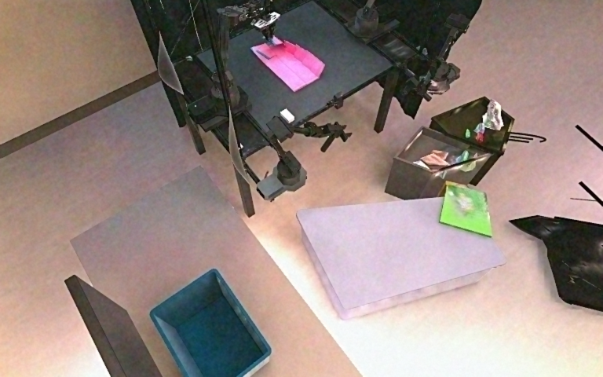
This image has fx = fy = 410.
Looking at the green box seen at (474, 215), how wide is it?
0.26 m
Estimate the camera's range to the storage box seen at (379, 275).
2.08 m
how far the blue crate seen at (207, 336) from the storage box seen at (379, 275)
0.94 m
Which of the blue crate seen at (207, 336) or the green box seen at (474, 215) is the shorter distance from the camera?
The blue crate
